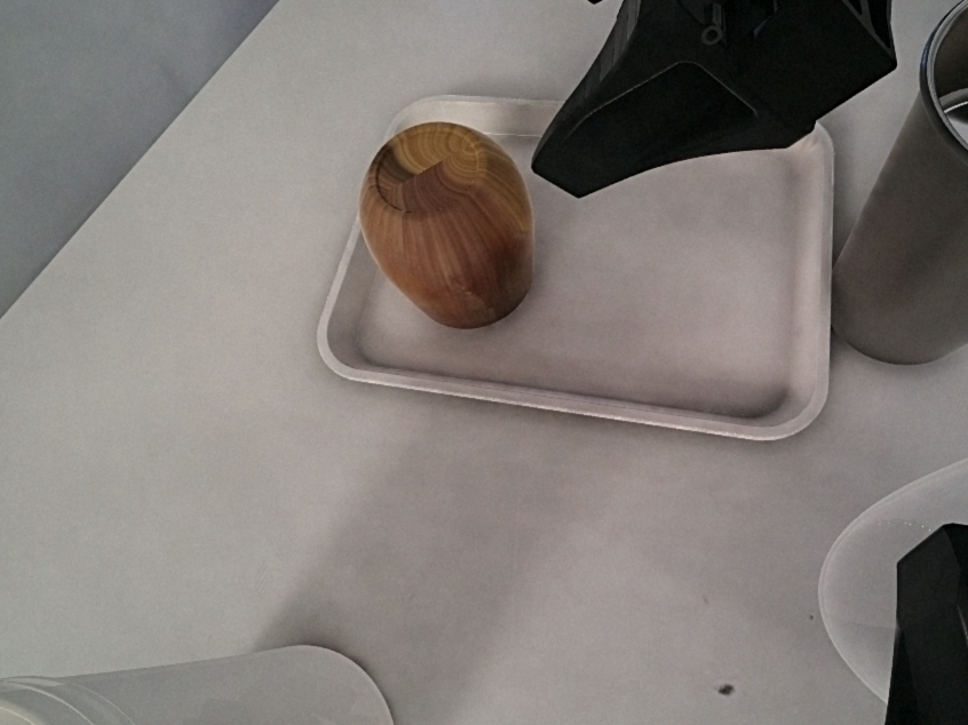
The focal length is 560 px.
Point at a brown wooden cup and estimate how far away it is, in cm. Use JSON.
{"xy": [418, 226], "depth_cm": 21.7}
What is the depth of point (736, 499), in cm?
24.2
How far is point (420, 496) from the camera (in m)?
0.26
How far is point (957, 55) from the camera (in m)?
0.18
